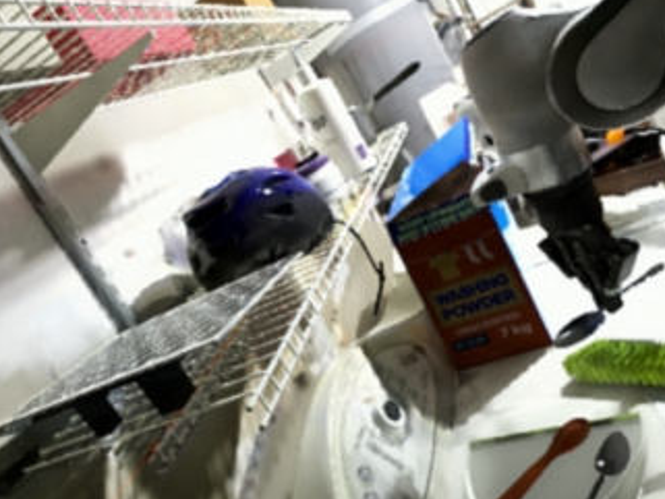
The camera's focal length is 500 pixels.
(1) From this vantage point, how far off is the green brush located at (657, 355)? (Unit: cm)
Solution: Depth: 60.1 cm.
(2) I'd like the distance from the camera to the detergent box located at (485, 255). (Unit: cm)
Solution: About 72.9 cm.
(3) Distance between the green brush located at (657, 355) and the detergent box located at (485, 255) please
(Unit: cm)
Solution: I get 24.0 cm.
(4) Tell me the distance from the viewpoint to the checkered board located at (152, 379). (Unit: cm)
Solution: That's 45.3 cm.
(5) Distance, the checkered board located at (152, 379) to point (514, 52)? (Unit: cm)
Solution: Roughly 45.6 cm.
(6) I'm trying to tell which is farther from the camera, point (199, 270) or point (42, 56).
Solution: Point (199, 270) is further away.
